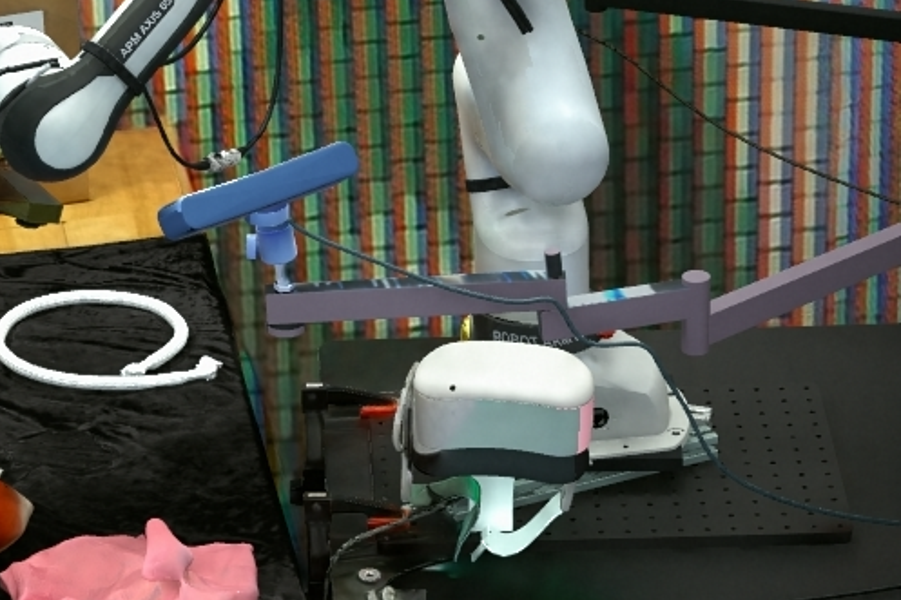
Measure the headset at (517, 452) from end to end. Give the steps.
True size ~ 16.9 cm
Endpoints: (408, 449), (589, 454)
Size in the image = sqrt((589 - 408)**2 + (454 - 449)**2) = 181 px
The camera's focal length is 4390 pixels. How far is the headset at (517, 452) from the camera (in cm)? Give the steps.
Depth = focal length * true size / size in the image = 4390 * 16.9 / 181 = 409.9 cm
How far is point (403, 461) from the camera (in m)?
4.116
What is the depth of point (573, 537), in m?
4.183
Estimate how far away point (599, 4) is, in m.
4.477
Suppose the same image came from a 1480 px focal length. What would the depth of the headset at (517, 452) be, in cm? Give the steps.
Depth = focal length * true size / size in the image = 1480 * 16.9 / 181 = 138.2 cm
